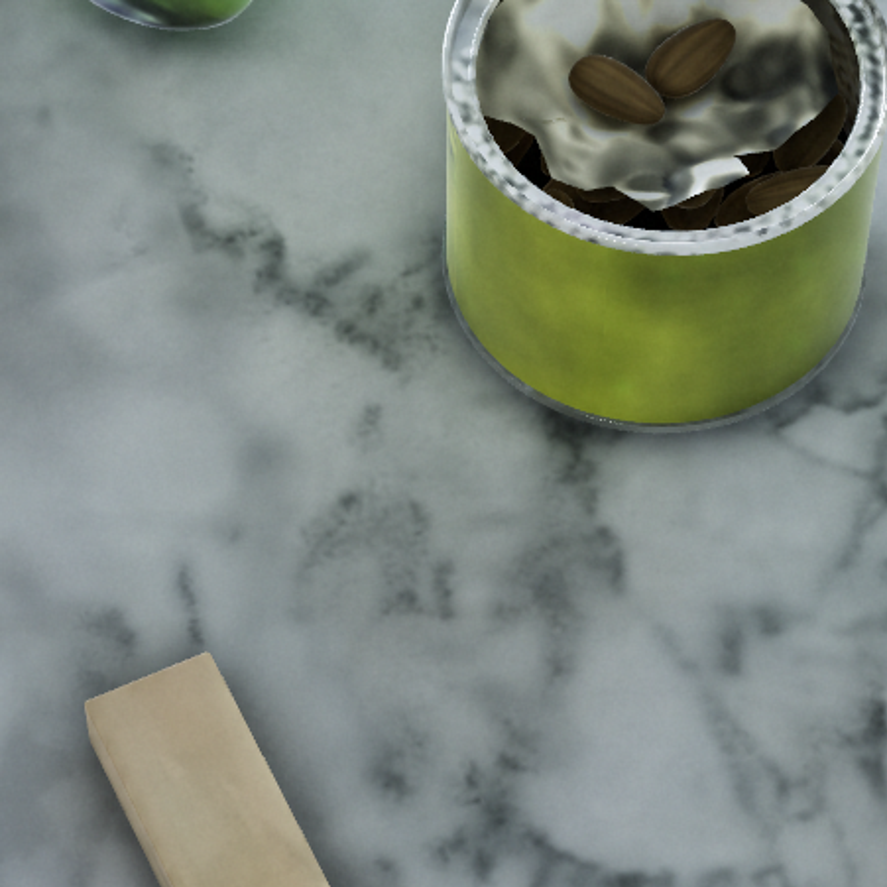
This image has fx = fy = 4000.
Query: The almond at (701,59) is how far from the camera? No need to be exact. Use a full sentence.
Result: Looking through the camera, the almond at (701,59) is about 30 inches away.
Query: The wooden block is how far from the camera? No need to be exact. Use a full sentence.
Result: Looking through the camera, the wooden block is about 28 inches away.
